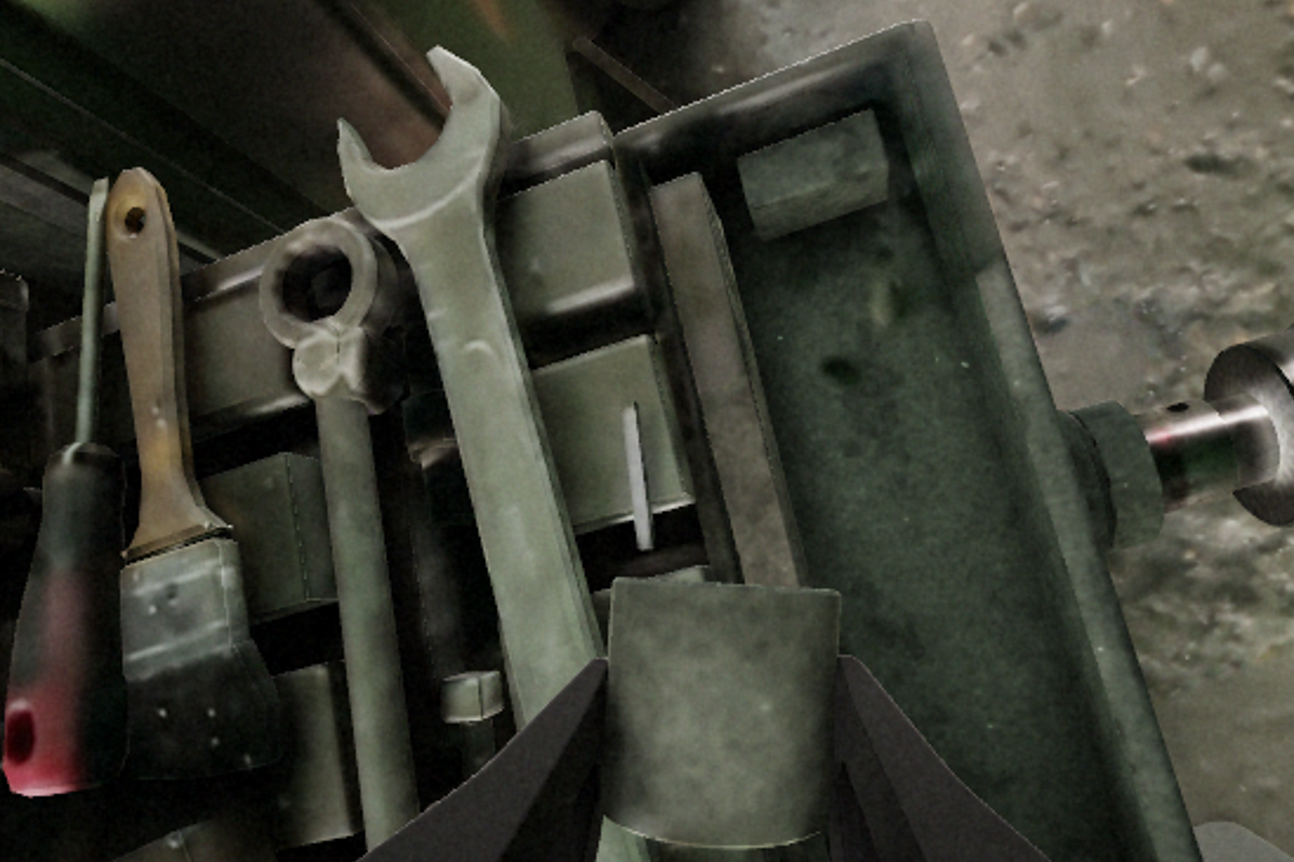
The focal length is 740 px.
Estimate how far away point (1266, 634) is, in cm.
102.6
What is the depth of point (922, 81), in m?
0.191
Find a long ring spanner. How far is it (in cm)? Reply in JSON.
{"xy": [350, 363], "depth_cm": 20.2}
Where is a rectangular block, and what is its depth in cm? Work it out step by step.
Position in the image: (830, 175)
Edges: (747, 199), (885, 152)
Apparent span = √((885 - 747)² + (199 - 152)²) = 146 px
Real span ≈ 4.0 cm
Depth = focal length × real span / apparent span = 740 × 4.0 / 146 = 20.3 cm
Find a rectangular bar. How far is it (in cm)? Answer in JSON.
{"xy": [771, 549], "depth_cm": 19.0}
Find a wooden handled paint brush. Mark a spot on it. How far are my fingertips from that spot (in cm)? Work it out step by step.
Where the fingertips would meet: at (722, 688), depth ≈ 11.1 cm
Wooden handled paint brush: at (187, 665), depth ≈ 19.8 cm
Forward = object depth - fingertip depth = 19.8 - 11.1 = 8.7 cm
Right of the fingertips ≈ -14.3 cm
Down from the fingertips ≈ 1.4 cm
Total distance = √(forward² + right² + down²) = √(8.7² + (-14.3)² + 1.4²) = 16.8 cm
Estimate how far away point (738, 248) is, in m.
0.234
